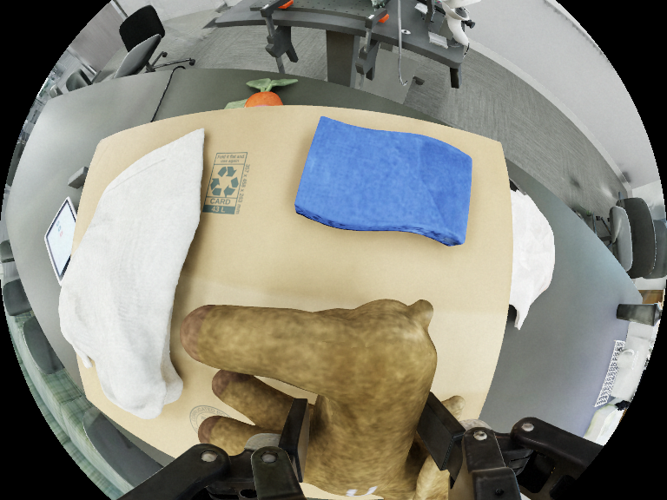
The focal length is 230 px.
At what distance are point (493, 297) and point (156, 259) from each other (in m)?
0.245

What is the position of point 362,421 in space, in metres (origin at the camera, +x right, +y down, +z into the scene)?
(0.011, 0.064, 0.069)

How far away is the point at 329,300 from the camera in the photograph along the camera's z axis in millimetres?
148

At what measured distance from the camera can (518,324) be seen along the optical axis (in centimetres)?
34.3

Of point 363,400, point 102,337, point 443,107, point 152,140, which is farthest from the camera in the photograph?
point 443,107

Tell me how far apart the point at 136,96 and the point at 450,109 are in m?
1.726

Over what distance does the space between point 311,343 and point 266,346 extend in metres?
0.015

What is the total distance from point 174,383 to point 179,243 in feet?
0.346

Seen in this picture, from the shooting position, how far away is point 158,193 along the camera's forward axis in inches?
5.47

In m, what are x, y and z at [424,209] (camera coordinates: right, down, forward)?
(0.054, -0.024, 0.130)

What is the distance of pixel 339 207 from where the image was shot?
129 millimetres

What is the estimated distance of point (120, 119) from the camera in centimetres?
45.5

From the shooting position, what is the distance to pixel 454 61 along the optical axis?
0.296 metres

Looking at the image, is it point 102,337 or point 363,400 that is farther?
point 102,337

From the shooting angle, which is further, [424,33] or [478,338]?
[424,33]

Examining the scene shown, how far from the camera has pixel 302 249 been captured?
15.1cm

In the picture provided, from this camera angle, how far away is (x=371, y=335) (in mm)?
77
